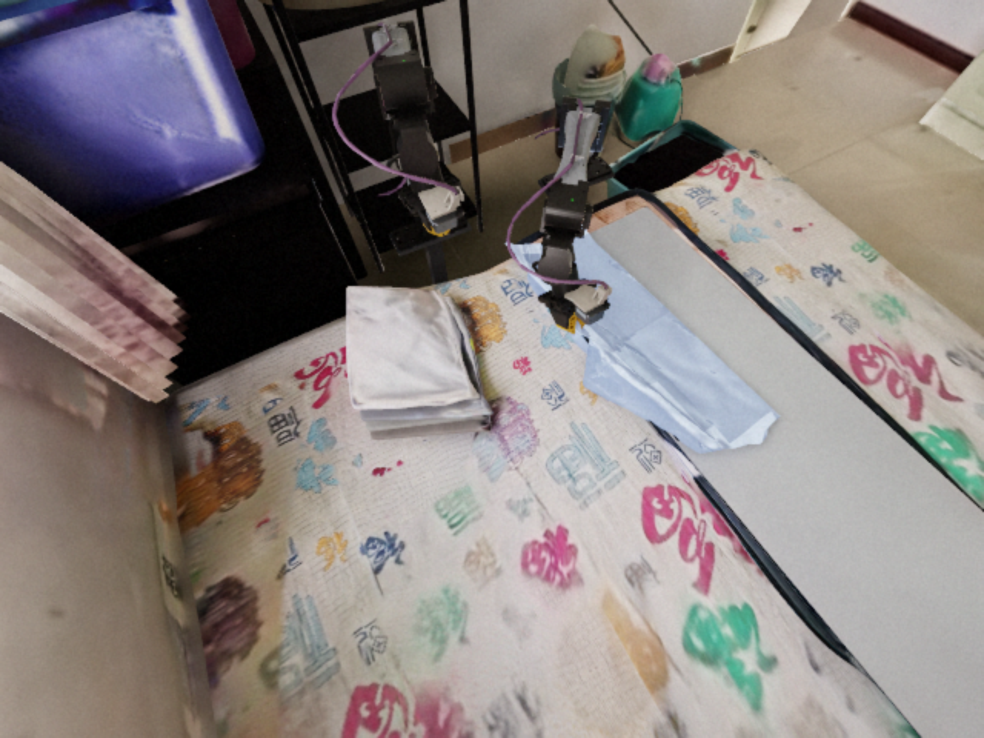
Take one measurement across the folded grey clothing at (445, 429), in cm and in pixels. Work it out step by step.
Real size ≈ 24.2 cm
Edges: (372, 439), (490, 423)
Size in the image = sqrt((490 - 372)^2 + (439 - 423)^2) = 119 px
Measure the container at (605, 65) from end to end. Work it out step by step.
Real size ≈ 20.7 cm
Edges: (570, 54), (623, 65)
Size in the image = sqrt((623 - 570)^2 + (65 - 54)^2) = 54 px
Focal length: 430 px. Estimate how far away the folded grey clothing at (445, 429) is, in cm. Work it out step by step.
Distance = focal length * real size / size in the image = 430 * 24.2 / 119 = 87.4 cm
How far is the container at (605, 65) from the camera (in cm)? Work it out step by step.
Distance = focal length * real size / size in the image = 430 * 20.7 / 54 = 164.8 cm
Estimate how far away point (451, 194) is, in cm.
68.4
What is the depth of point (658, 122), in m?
1.911
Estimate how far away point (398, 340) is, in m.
0.894
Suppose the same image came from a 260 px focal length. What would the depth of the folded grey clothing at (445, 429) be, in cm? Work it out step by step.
Distance = focal length * real size / size in the image = 260 * 24.2 / 119 = 52.9 cm
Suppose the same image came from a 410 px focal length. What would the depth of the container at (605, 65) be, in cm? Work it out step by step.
Distance = focal length * real size / size in the image = 410 * 20.7 / 54 = 157.2 cm
